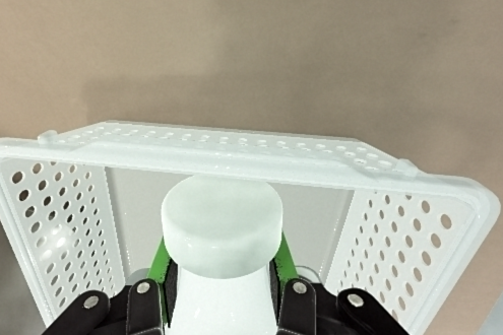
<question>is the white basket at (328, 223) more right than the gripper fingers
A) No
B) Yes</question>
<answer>B</answer>
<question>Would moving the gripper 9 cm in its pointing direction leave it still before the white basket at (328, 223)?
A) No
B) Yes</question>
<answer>A</answer>
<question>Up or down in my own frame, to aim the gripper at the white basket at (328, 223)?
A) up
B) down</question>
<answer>B</answer>
